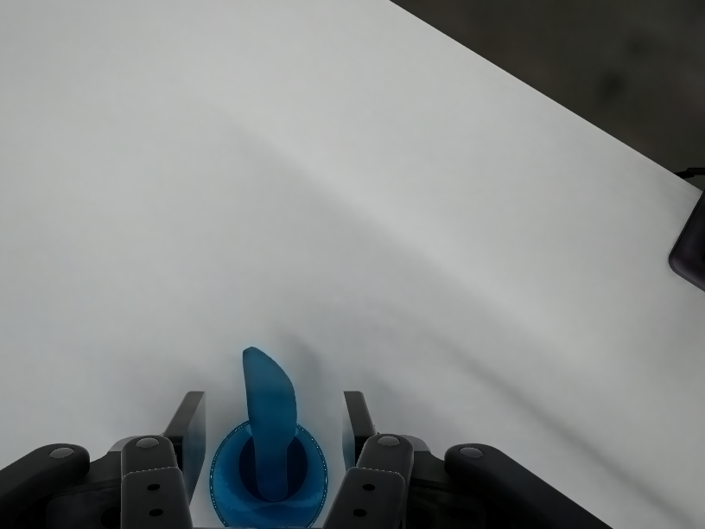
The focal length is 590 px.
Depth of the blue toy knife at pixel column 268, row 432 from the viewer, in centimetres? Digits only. 20.9
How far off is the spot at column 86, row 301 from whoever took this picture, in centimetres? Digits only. 27.7
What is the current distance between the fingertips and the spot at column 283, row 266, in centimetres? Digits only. 10.2
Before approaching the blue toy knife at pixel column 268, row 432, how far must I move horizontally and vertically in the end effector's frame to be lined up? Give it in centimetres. 0.3 left, 1.2 down
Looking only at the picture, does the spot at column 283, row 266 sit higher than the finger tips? yes
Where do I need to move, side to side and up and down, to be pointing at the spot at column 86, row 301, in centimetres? 9.1 left, 2.1 up
